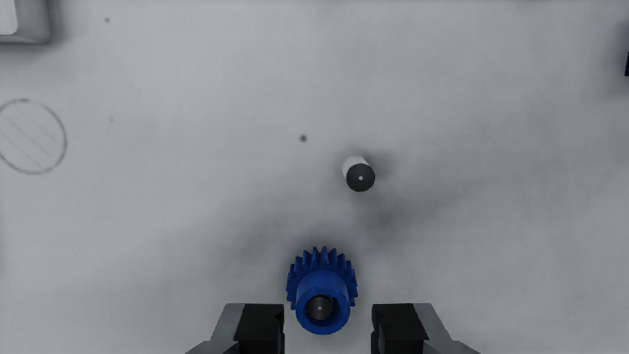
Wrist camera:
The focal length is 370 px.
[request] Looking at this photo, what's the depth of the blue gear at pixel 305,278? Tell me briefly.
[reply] Somewhere near 10.9 centimeters.
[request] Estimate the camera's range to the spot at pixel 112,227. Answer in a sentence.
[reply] The spot at pixel 112,227 sits about 11.9 centimeters away.
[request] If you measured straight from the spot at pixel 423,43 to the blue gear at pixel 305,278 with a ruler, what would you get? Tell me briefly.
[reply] Roughly 7.7 centimeters in a straight line.
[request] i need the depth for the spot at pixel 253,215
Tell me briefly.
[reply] Approximately 11.8 centimeters.
